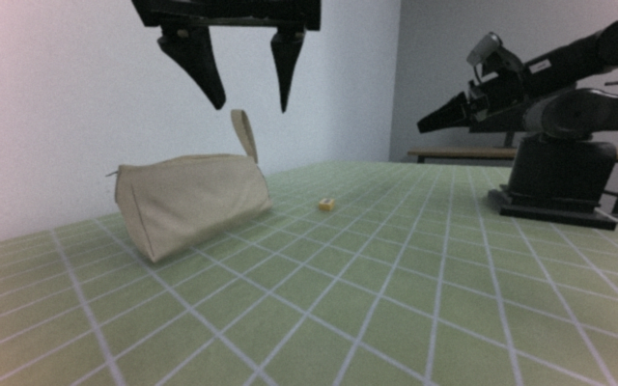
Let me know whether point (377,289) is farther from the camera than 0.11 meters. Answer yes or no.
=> Yes.
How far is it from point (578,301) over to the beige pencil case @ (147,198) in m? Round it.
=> The real-world distance between point (578,301) and the beige pencil case @ (147,198) is approximately 0.39 meters.
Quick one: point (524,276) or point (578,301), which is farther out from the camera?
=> In this photo, of point (578,301) and point (524,276), the more distant one is point (524,276).
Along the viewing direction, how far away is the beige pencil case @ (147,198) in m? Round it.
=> The beige pencil case @ (147,198) is at a depth of 0.21 meters.
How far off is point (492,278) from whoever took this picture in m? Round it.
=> In this image, the depth of point (492,278) is roughly 0.19 meters.
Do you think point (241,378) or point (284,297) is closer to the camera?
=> Comparing how far point (241,378) and point (284,297) are from the camera, the nearer is point (241,378).
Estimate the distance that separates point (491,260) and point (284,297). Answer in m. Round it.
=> Point (491,260) and point (284,297) sit about 0.21 meters from each other.
